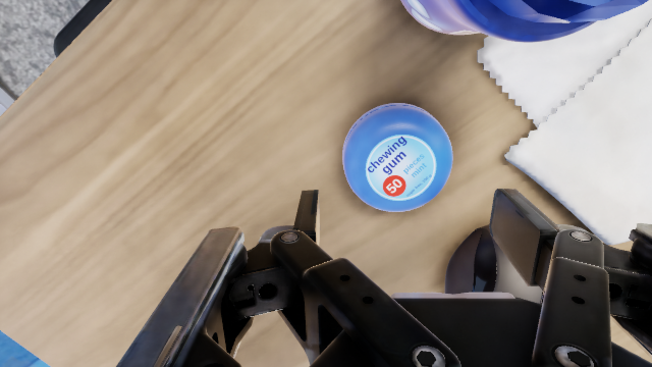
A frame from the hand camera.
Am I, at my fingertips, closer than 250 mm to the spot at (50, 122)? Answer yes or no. Yes.
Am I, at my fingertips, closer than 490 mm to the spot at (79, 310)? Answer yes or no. Yes.
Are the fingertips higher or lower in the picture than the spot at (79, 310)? Higher.
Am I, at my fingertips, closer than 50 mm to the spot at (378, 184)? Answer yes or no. Yes.
